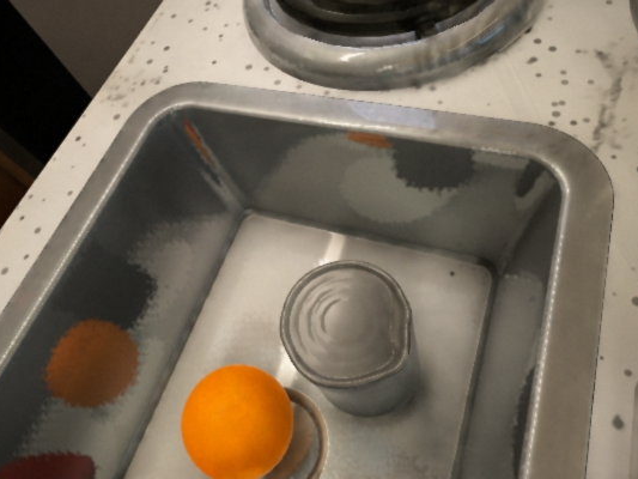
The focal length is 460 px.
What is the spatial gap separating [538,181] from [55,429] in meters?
0.194

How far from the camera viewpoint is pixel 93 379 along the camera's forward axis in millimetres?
179

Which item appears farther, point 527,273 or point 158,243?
point 158,243

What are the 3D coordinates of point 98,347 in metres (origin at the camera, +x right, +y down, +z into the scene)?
(-0.087, 0.043, 0.180)

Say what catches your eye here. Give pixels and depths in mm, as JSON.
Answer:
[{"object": "orange fruit", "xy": [225, 424], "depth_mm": 157}, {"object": "grey cylinder", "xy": [368, 375], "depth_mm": 135}]

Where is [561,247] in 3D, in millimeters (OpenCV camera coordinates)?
(72, 2, 135)

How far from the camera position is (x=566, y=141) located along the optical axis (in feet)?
0.499

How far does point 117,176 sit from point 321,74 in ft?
0.297

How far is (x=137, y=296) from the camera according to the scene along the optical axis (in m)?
0.193

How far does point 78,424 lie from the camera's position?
0.575ft

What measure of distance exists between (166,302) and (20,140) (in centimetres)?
25.6

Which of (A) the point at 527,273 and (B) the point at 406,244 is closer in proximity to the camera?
(A) the point at 527,273

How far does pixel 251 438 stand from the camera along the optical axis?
0.157 metres

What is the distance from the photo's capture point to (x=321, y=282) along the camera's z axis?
15.3 cm

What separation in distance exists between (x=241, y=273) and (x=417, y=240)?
0.288ft

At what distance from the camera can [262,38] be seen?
194mm

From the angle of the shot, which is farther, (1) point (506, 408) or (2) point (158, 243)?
(2) point (158, 243)

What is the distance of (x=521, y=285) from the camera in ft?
0.524
